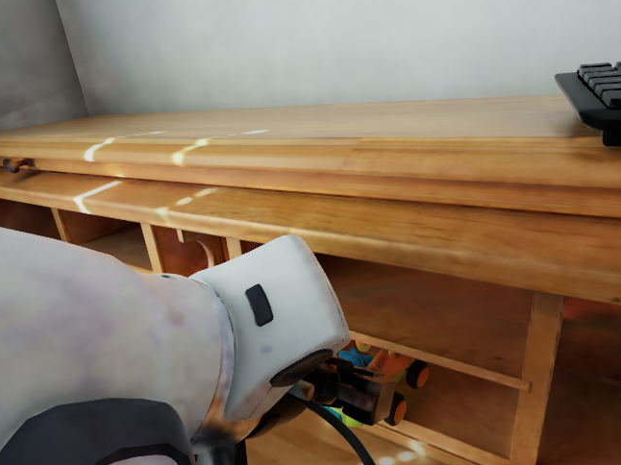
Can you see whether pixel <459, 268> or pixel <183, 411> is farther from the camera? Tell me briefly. That's pixel <459, 268>.
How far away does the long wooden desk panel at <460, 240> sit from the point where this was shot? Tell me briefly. About 22.3cm from the camera.
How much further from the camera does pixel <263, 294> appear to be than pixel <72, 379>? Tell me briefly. Pixel <263, 294> is farther by 7.5cm.
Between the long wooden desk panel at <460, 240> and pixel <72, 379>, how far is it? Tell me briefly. 18.9cm
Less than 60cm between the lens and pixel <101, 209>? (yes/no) yes
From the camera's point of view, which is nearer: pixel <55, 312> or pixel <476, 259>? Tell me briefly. Pixel <55, 312> is in front.
